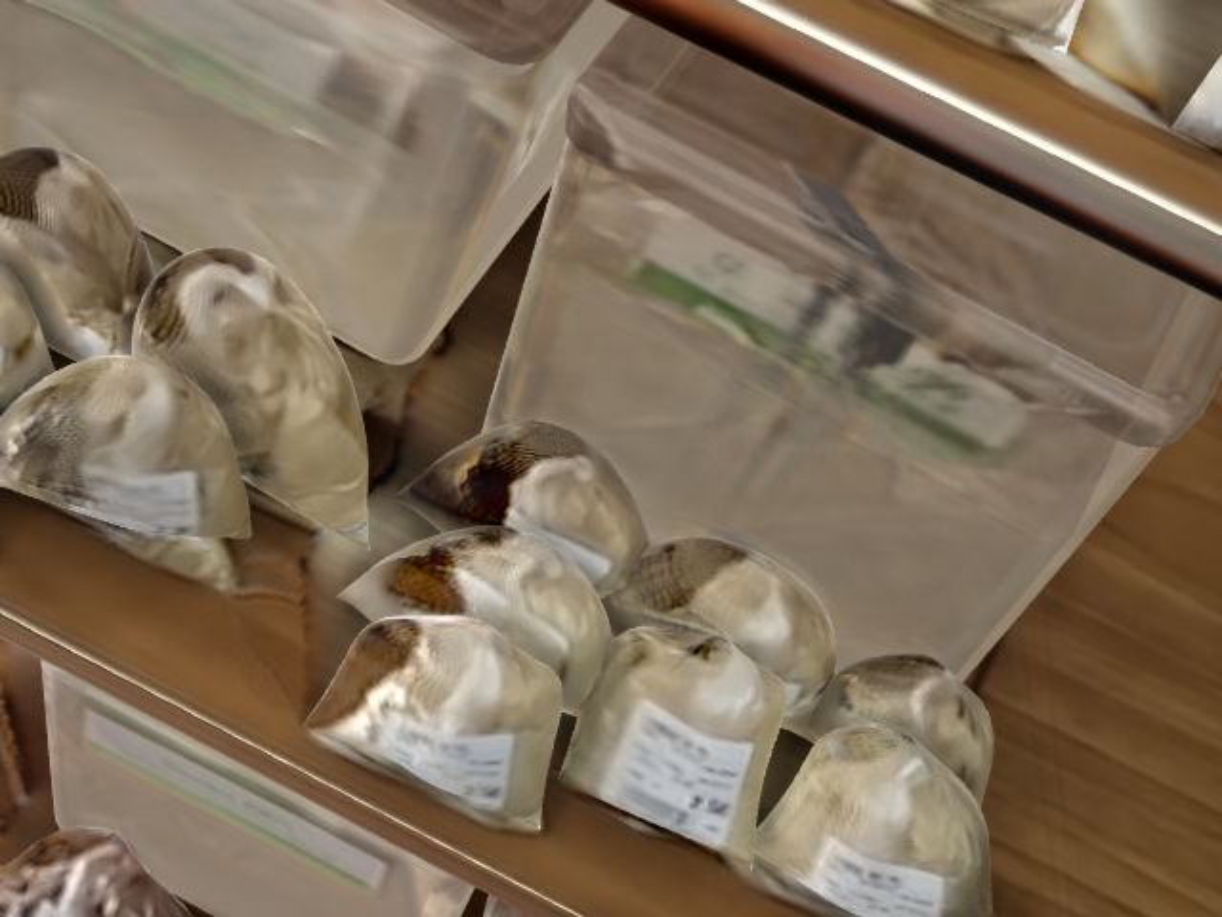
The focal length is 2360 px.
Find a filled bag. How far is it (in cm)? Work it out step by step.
Position in the image: (312, 451)
Edge pixels: (166, 266), (366, 490)
Size in the image = √((366 − 166)² + (490 − 266)²) = 300 px
True size ≈ 9.8 cm
Distance = focal length × true size / size in the image = 2360 × 9.8 / 300 = 77.1 cm
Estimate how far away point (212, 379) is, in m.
0.753
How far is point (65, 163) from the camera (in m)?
0.777
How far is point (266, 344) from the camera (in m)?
0.751
